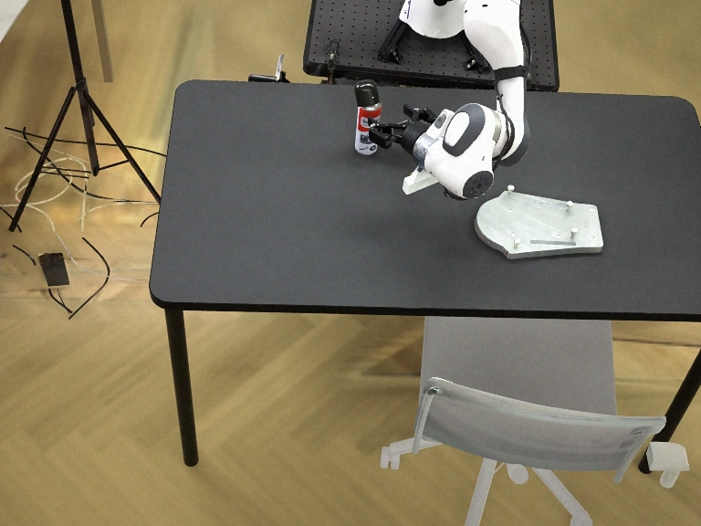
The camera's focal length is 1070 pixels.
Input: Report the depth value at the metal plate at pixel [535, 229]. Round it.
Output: ~2.4 metres.
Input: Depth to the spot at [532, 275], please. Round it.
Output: ~2.3 metres.
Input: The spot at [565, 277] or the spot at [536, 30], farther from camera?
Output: The spot at [536, 30].
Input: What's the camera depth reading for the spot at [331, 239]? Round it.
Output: ~2.3 metres.
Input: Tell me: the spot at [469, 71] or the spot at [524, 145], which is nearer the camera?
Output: The spot at [524, 145].
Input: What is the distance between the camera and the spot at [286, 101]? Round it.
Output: ~2.6 metres.
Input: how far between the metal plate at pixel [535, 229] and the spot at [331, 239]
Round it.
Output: ~0.5 metres.
